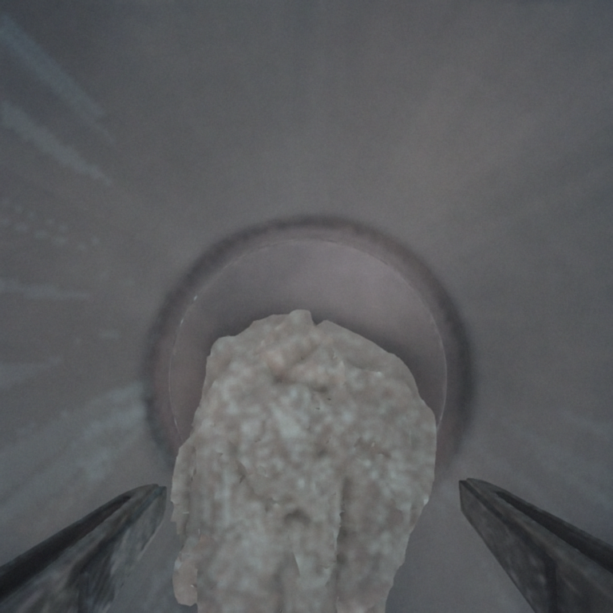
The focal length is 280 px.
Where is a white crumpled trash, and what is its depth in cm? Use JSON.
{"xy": [286, 496], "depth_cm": 7.5}
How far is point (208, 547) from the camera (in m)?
0.064
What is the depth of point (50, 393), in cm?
10.2
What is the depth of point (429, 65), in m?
0.070
